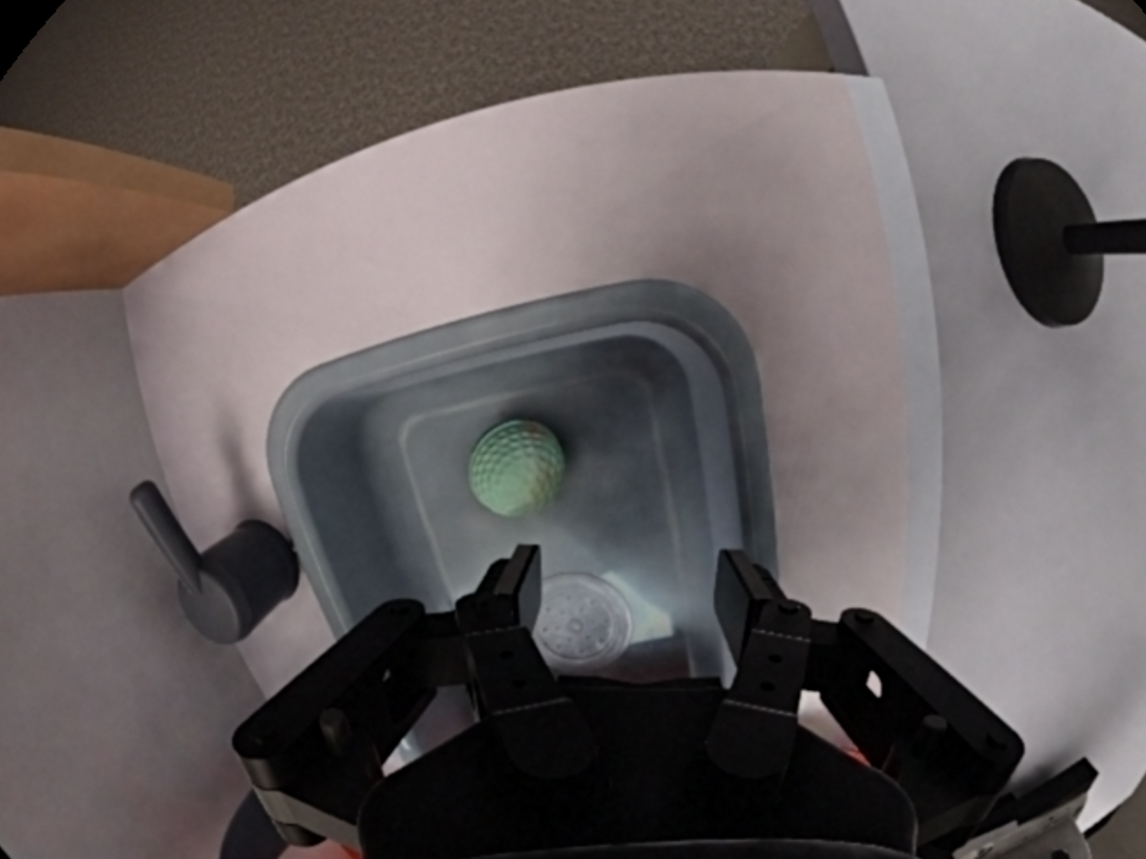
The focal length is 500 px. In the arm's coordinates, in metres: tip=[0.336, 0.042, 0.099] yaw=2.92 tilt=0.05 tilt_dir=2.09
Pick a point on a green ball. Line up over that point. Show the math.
Green ball: pixel (519, 459)
Spot straight below the gripper: (618, 496)
Offset right in the image: about -0.040 m
Offset up in the image: about 0.027 m
Image right, in the arm's axes = (cos(yaw), sin(yaw)) = (cos(2.92), sin(2.92)) = (-0.976, 0.220)
Image up, in the arm's axes = (-sin(yaw), cos(yaw)) = (-0.220, -0.976)
Move = offset right * image right + offset up * image up = -0.040 * (-0.976, 0.220) + 0.027 * (-0.220, -0.976) = (0.033, -0.035) m
Goal = tip + move = (0.336, 0.042) + (0.033, -0.035) = (0.369, 0.007) m
Distance to move = sqrt(0.033^2 + (-0.035)^2) = 0.048 m
Lined up before the move (within 0.02 m)? 0.048 >= 0.02, so no
